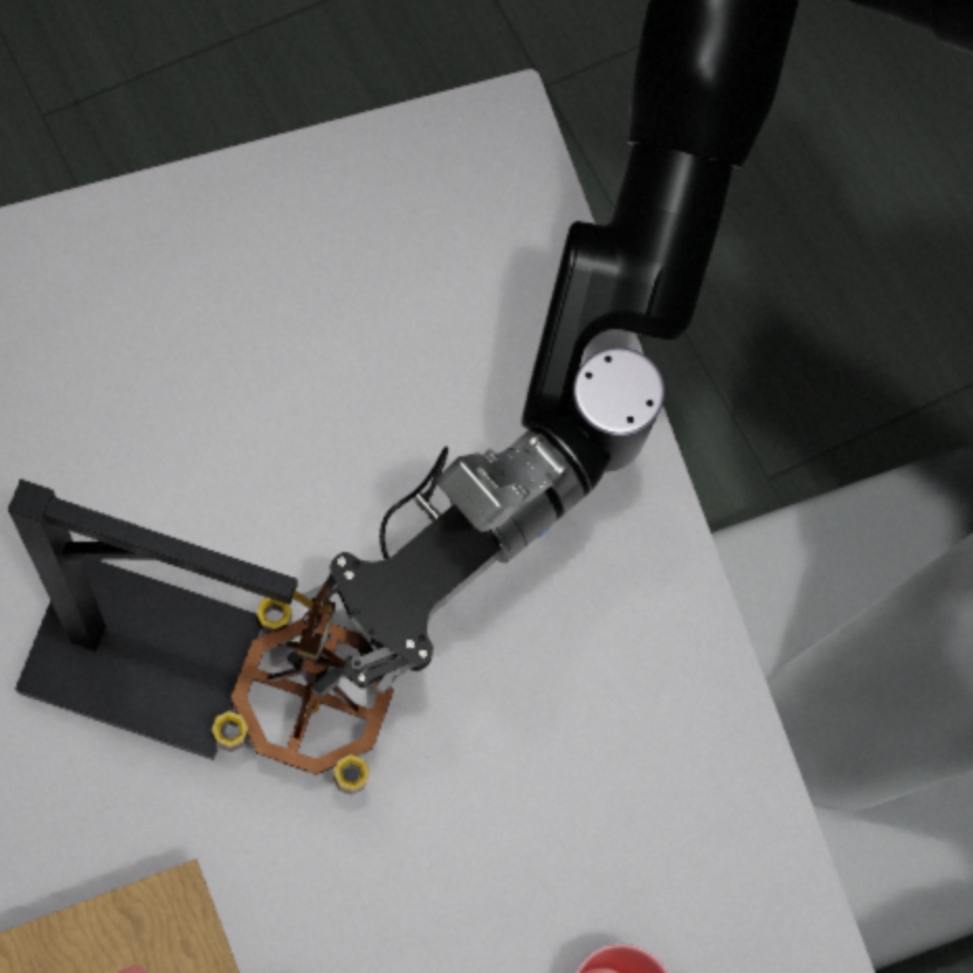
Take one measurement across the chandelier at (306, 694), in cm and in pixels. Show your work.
True size: about 10.5 cm
Edge pixels: (239, 671), (383, 722)
Apparent size = sqrt((383 - 239)^2 + (722 - 671)^2) = 153 px
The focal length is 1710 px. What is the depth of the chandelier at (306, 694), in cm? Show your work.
Distance from the camera = focal length * true size / apparent size = 1710 * 10.5 / 153 = 117.4 cm
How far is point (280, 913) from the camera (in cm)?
119.7
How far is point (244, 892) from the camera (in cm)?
120.0
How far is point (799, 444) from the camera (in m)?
2.089
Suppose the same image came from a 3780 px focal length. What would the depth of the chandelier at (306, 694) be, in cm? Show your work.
Distance from the camera = focal length * true size / apparent size = 3780 * 10.5 / 153 = 259.4 cm
